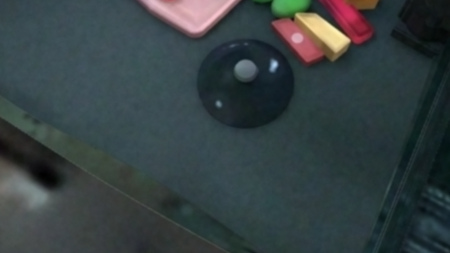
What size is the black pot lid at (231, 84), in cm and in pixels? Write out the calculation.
Physical span ≈ 11.9 cm
Opposite edges: (196, 84), (294, 84)
Apparent span = 294 − 196 = 98 px
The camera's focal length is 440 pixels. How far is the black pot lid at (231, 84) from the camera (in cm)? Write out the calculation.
Distance = focal length × physical span ÷ apparent span = 440 × 11.9 ÷ 98 = 53.4 cm
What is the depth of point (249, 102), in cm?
51.5
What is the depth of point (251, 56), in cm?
54.1
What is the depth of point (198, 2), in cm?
58.3
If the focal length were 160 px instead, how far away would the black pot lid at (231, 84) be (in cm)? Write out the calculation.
Distance = focal length × physical span ÷ apparent span = 160 × 11.9 ÷ 98 = 19.4 cm
